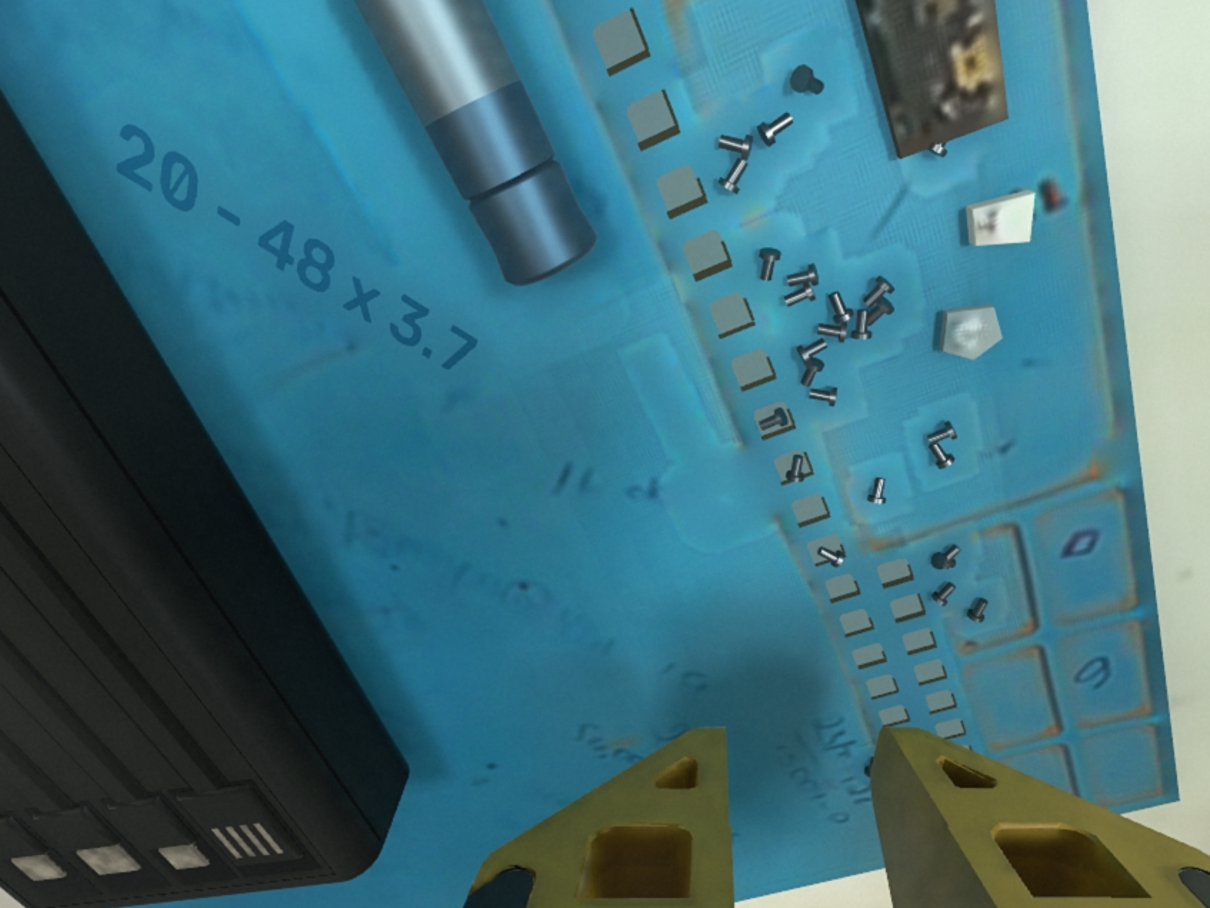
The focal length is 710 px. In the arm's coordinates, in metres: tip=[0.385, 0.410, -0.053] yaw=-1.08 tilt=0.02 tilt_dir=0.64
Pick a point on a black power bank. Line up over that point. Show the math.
Black power bank: at (69, 318)
Going straight down, the gripper lands at: (777, 623)
Error right in the image ≈ -0.088 m
Error up in the image ≈ 0.060 m
Image right, in the arm's axes = (cos(yaw), sin(yaw)) = (cos(-1.08), sin(-1.08)) = (0.471, -0.882)
Image up, in the arm's axes = (-sin(yaw), cos(yaw)) = (0.882, 0.471)
Move = error right · image right + error up · image up = -0.088 · (0.471, -0.882) + 0.060 · (0.882, 0.471) = (0.011, 0.106) m
Target = tip + move = (0.385, 0.410) + (0.011, 0.106) = (0.396, 0.516) m
Distance to move = √(0.011² + 0.106²) = 0.107 m
Lined up already (within 0.02 m)? 0.107 ≥ 0.02, so no
